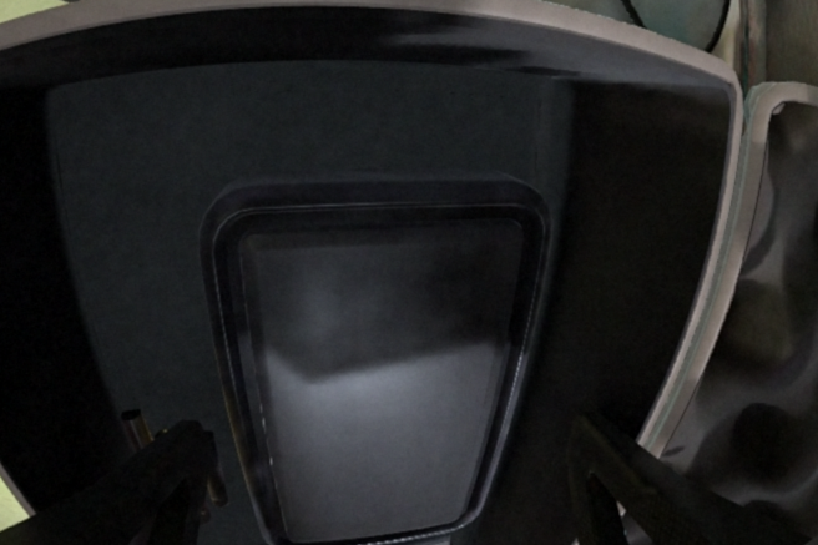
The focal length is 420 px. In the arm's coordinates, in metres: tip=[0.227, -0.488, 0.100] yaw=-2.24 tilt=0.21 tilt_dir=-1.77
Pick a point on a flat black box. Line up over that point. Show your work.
Flat black box: pixel (380, 429)
Going straight down, the gripper lands at: (377, 400)
Gap right in the picture ≈ 0.001 m
Gap up in the picture ≈ -0.012 m
Picture right, in the arm's axes = (cos(yaw), sin(yaw)) = (cos(-2.24), sin(-2.24)) = (-0.620, -0.784)
Picture up, in the arm's axes = (-sin(yaw), cos(yaw)) = (0.784, -0.620)
Move = gap right × picture right + gap up × picture up = 0.001 × (-0.620, -0.784) + (-0.012) × (0.784, -0.620) = (-0.010, 0.007) m
New position = tip + move = (0.227, -0.488) + (-0.010, 0.007) = (0.217, -0.481) m
Distance to move = √((-0.010)² + 0.007²) = 0.012 m
Lined up before moving (within 0.02 m)? 0.012 < 0.02, so yes
